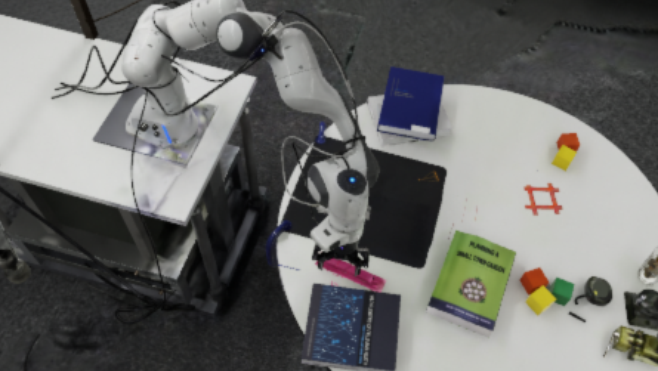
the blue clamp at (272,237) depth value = 1.70 m
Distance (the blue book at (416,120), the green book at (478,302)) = 0.61 m
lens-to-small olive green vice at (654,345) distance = 1.51 m
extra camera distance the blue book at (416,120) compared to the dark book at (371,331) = 0.36 m
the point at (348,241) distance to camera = 1.44 m
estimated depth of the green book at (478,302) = 1.59 m
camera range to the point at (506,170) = 1.89 m
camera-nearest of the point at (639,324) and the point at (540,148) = the point at (639,324)
